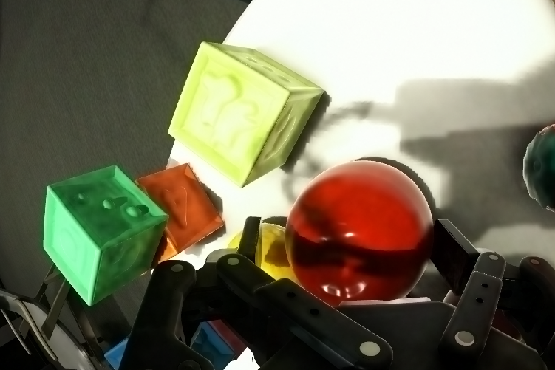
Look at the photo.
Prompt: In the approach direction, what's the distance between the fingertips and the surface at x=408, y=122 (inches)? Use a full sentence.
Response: To be level with the surface at x=408, y=122, the gripper must still advance 0.8 in.

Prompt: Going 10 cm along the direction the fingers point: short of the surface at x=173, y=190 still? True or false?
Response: False.

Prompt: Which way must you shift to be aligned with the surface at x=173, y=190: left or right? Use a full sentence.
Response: The lateral correction needed for the surface at x=173, y=190 is to the left.

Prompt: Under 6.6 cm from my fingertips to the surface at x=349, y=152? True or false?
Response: True.

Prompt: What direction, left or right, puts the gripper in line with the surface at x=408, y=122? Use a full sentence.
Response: To line up with the surface at x=408, y=122, the gripper must shift right.

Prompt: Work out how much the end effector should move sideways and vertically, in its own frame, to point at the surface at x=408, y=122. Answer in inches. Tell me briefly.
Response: Shift 1.4 in right and 2.0 in up.

